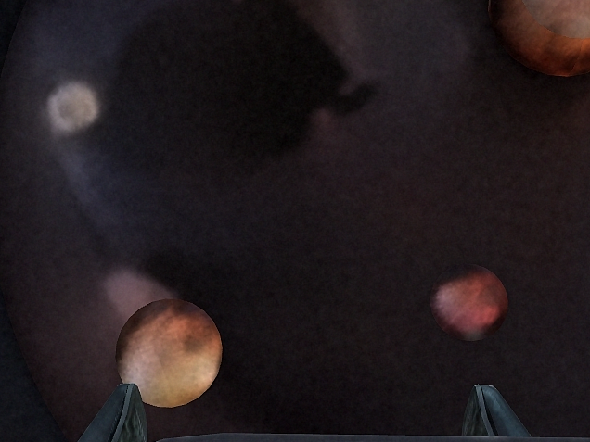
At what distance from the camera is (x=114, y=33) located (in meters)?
0.23

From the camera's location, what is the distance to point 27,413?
0.19m

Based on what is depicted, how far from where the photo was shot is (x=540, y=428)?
201mm

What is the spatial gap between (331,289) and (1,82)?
0.13 m

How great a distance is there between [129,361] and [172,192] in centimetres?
5.5

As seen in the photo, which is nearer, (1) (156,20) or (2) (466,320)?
(2) (466,320)

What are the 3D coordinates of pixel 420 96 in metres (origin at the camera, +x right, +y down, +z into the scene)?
(0.041, -0.040, 0.223)

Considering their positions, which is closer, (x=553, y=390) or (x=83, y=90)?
(x=553, y=390)

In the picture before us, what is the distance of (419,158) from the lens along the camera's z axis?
21.9 centimetres

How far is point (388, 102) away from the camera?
223 mm

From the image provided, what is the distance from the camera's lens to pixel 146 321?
0.679 ft

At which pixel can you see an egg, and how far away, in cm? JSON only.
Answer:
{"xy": [160, 367], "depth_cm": 20.2}

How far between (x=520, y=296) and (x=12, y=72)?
18.0 centimetres

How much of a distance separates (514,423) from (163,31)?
173 millimetres

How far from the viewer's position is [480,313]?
0.21m

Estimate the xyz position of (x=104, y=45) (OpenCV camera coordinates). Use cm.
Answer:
(-6.4, -5.9, 23.0)

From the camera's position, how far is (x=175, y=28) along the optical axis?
0.23 m

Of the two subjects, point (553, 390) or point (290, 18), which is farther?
point (290, 18)
